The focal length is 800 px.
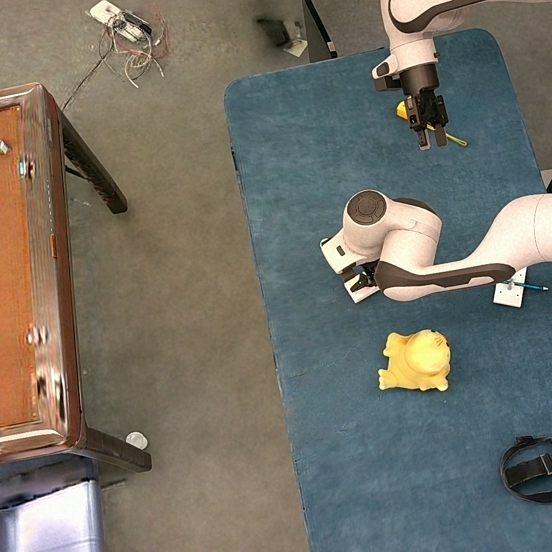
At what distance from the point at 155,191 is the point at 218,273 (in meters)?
0.397

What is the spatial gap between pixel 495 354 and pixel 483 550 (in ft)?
1.378

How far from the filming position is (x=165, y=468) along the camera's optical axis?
2.549 m

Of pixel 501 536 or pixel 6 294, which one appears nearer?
pixel 501 536

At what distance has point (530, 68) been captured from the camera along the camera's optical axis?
2.864 meters

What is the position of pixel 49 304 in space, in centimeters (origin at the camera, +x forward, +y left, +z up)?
(193.3, 55.0, -7.0)

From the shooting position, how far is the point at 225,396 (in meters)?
2.603

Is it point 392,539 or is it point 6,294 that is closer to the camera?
point 392,539

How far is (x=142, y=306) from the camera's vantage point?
273.3 cm

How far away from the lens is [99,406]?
263.7 cm

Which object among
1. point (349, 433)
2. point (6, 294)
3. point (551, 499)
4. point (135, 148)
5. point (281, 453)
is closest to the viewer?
point (551, 499)

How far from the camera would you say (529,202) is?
1280 millimetres

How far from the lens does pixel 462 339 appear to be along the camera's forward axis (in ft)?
5.940

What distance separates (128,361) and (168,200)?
1.950 ft

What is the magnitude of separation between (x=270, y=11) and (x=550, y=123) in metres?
1.132

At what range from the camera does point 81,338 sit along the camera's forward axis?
107.07 inches

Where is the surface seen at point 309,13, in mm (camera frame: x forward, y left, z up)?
(2273, -95, 751)
